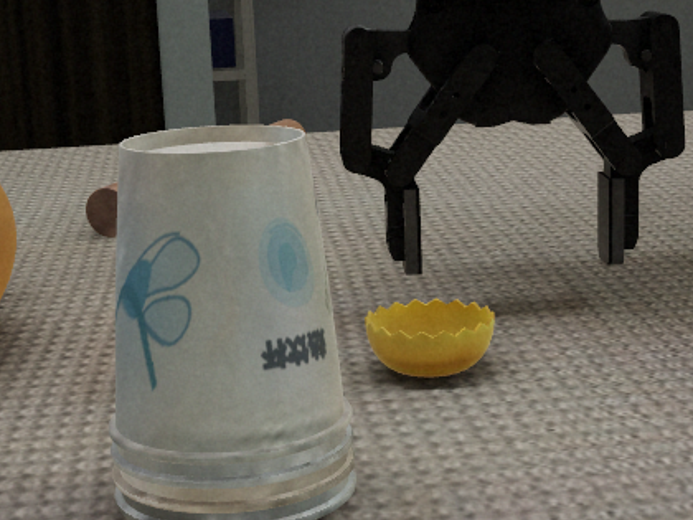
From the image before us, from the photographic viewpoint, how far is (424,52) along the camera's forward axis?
2.016 feet

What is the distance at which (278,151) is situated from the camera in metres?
0.41

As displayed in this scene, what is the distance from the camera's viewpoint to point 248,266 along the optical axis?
1.346 ft

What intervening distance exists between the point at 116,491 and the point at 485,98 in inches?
9.88

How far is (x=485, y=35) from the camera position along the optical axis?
0.61 meters

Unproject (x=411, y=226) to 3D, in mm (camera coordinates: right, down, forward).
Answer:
(27, -14, 630)

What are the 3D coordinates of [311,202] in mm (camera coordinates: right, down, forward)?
(-10, -16, 427)

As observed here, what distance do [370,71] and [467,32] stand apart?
0.04 metres

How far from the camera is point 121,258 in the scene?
0.42 meters

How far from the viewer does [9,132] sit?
1.65 metres

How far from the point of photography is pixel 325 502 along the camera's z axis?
1.421 ft

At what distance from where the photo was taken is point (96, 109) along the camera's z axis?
173.0cm

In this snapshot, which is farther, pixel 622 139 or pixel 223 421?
pixel 622 139

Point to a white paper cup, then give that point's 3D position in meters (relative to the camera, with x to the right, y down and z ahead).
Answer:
(213, 354), at (-0.036, 0.026, 0.412)

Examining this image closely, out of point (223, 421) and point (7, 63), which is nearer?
point (223, 421)

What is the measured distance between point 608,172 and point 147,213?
0.919 feet

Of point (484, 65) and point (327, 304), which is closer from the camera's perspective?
point (327, 304)

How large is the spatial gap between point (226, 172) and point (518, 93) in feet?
0.79
